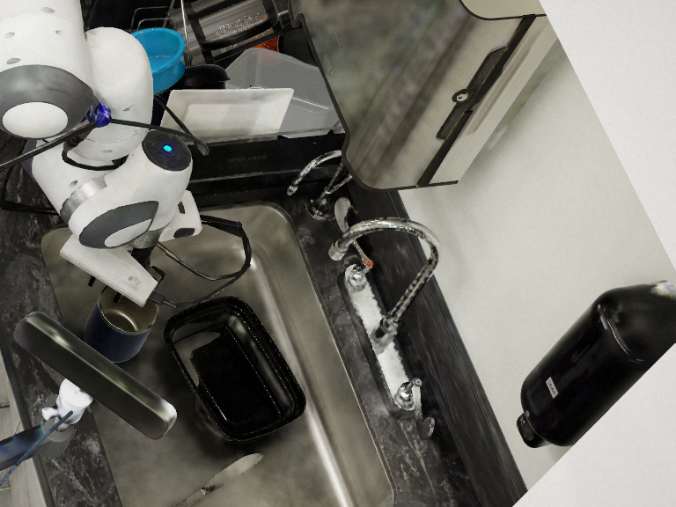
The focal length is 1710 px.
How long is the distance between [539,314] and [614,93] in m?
0.770

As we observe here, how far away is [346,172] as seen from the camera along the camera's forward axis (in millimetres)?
2584

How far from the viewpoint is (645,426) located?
1558 millimetres

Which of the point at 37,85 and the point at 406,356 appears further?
the point at 406,356

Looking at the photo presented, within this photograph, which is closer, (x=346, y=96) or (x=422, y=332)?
(x=346, y=96)

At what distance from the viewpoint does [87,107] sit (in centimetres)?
184.5

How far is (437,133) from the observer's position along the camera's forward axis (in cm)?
216.7

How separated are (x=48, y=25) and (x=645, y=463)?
77.2 centimetres

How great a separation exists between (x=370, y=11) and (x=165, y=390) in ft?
2.302

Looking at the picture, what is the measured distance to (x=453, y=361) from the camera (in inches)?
96.46

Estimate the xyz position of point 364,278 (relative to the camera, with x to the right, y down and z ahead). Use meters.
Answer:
(0.040, 0.037, 2.535)

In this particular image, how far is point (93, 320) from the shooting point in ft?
8.128

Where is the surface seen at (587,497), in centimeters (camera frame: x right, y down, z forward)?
(24.2, 23.6, 165.3)

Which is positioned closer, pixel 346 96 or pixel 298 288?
pixel 346 96

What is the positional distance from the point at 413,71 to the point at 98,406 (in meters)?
0.737

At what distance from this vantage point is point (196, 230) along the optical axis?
7.707 ft

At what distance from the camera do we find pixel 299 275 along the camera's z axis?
2.602 metres
